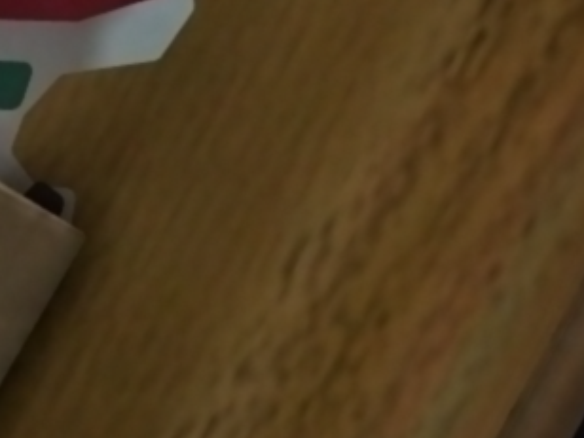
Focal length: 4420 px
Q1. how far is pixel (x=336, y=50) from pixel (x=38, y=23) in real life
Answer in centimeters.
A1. 4 cm

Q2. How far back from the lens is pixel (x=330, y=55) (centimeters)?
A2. 46 cm

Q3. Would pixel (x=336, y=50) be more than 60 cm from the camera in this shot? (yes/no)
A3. no

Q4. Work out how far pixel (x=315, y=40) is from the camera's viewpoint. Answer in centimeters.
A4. 46 cm

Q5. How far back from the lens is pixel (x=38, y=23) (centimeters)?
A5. 48 cm

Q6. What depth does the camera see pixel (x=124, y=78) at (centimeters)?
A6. 47 cm

